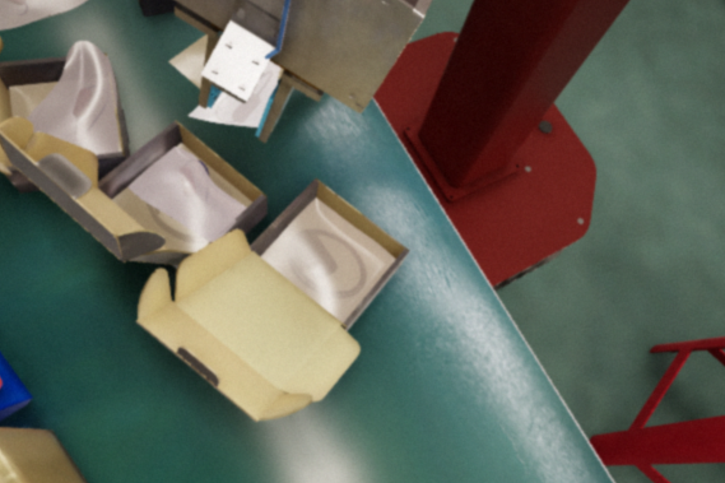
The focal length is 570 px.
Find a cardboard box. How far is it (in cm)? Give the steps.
Location: (212, 329)
Edge pixels: (216, 239), (357, 356)
Size in the image = sqrt((357 - 216)**2 + (356 - 239)**2) = 183 px
Actual size ~ 13.6 cm
Distance = focal length * actual size / size in the image = 570 * 13.6 / 183 = 42.4 cm
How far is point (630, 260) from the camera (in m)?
1.47
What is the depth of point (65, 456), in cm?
41.0
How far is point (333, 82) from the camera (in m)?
0.32
